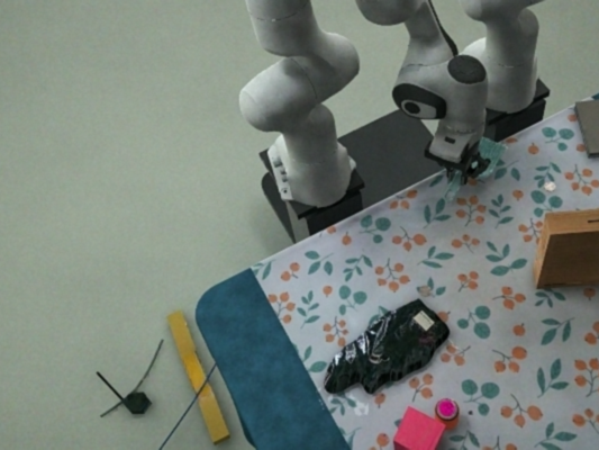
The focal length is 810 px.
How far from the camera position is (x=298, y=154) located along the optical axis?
168.4cm

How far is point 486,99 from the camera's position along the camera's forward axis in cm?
151.6

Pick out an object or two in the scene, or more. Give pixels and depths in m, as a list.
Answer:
- pink cube [411, 428]: 1.465 m
- orange cylinder [450, 406]: 1.485 m
- black hexagonal block [139, 403]: 2.353 m
- yellow bar [179, 334]: 2.454 m

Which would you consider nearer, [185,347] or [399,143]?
[185,347]

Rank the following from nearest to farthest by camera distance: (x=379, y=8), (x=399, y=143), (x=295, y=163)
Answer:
1. (x=379, y=8)
2. (x=295, y=163)
3. (x=399, y=143)

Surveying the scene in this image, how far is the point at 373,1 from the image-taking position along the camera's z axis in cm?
135.1

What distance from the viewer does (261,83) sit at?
1.511m

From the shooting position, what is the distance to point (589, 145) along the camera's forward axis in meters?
1.798

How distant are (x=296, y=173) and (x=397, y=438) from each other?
0.602 metres

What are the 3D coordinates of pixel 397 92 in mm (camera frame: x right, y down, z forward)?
(186, -251, 1540)

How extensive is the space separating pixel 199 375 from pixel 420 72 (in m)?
1.236

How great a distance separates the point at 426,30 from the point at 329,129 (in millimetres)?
274

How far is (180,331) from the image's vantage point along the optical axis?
2.460 metres

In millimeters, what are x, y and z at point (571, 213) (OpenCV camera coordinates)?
(501, -22, 1487)

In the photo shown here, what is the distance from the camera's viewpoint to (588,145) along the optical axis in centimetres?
179.8

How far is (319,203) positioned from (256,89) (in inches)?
14.88

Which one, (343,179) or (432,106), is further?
(343,179)

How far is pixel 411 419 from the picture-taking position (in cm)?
147.4
